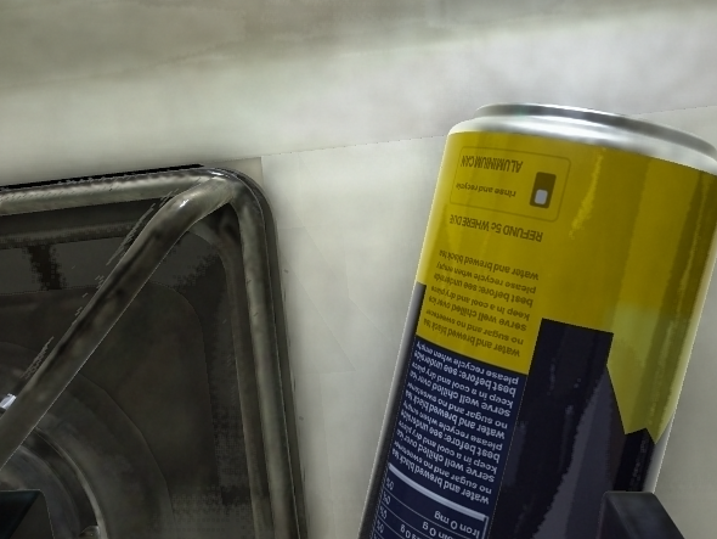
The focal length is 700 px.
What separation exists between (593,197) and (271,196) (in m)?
0.091

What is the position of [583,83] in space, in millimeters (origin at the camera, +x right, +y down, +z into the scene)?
(57, -47, 177)

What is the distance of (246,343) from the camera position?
186 mm

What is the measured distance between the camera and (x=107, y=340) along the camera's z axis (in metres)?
0.212

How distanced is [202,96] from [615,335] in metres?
0.120

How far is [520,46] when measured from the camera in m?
0.177

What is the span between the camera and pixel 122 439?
0.701ft

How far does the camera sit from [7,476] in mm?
193

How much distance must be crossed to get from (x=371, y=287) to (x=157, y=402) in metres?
0.079

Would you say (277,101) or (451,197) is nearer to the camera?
(451,197)

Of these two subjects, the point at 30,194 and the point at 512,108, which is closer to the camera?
the point at 512,108

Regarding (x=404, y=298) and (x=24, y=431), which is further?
(x=404, y=298)

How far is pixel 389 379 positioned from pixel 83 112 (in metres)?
0.108

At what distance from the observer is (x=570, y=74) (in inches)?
6.97

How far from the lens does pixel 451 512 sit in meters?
0.129

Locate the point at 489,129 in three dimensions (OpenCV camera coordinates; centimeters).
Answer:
(2.4, -2.6, 13.1)

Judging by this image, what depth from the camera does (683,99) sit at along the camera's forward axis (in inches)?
6.92
